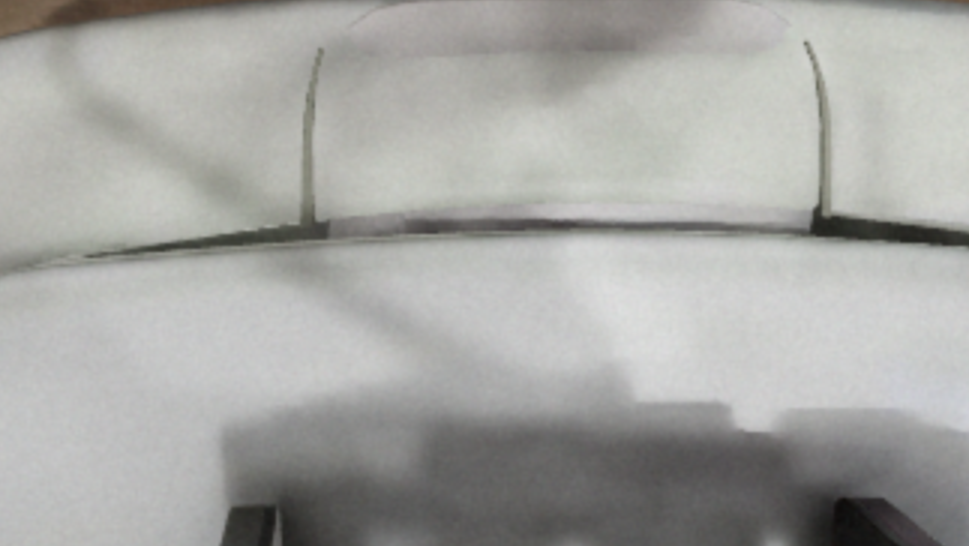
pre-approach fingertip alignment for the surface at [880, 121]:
right by 5.7cm / up by 6.7cm
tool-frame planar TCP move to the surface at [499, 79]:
left by 0.7cm / up by 7.4cm
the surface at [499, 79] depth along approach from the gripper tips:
1.0cm
